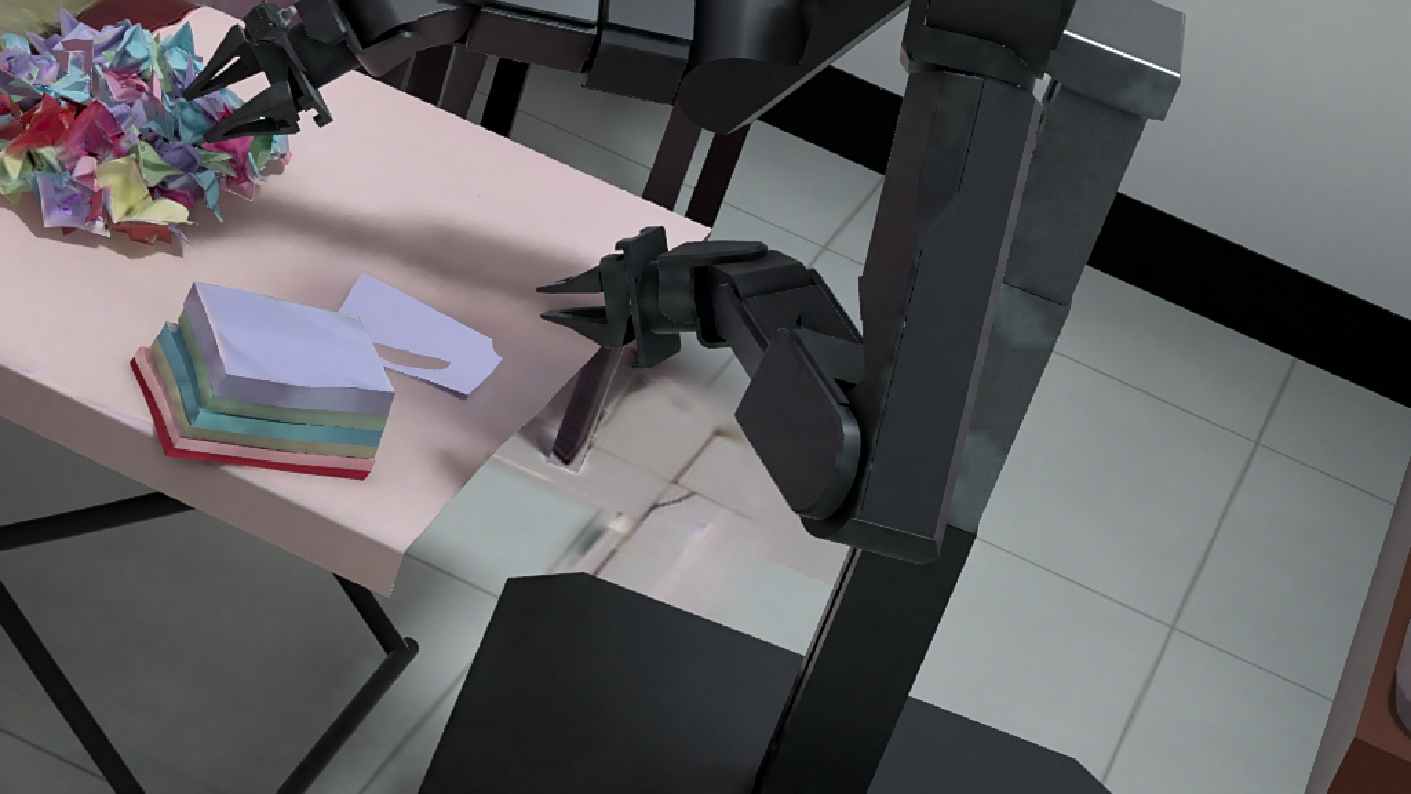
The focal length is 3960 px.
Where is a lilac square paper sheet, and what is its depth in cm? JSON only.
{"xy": [386, 317], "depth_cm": 336.5}
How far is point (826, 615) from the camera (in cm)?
328.6
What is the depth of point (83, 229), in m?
3.289
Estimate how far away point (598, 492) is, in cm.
433.0
